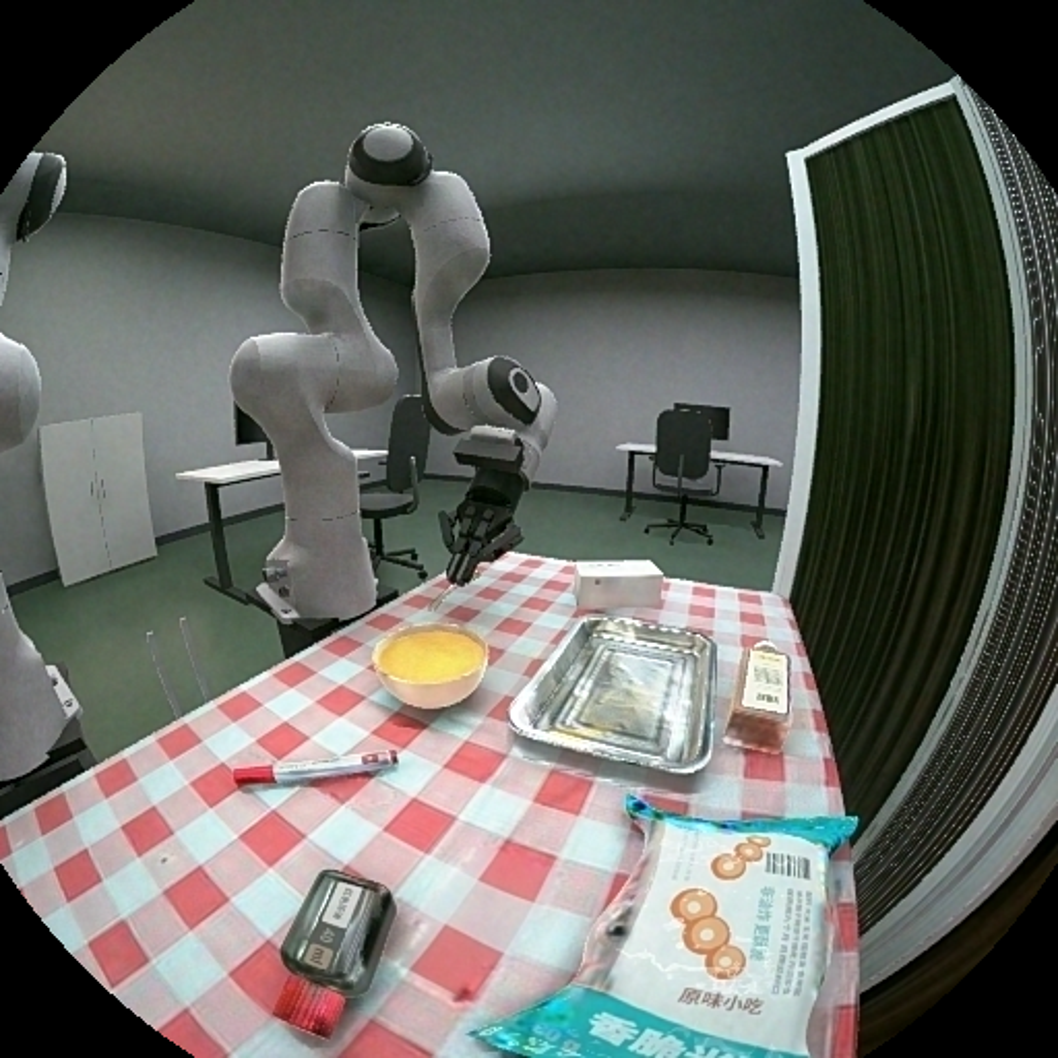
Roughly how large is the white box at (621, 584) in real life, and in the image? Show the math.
True size ≈ 13.7 cm
Edges: (574, 586), (663, 583)
Apparent size = √((663 - 574)² + (586 - 583)²) = 89 px
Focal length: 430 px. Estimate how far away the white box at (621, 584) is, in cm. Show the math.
Depth = focal length × true size / apparent size = 430 × 13.7 / 89 = 66.2 cm
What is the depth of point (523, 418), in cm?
60.4
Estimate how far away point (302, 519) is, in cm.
51.3
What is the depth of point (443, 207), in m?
0.48
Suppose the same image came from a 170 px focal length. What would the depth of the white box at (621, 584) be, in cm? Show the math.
Depth = focal length × true size / apparent size = 170 × 13.7 / 89 = 26.2 cm
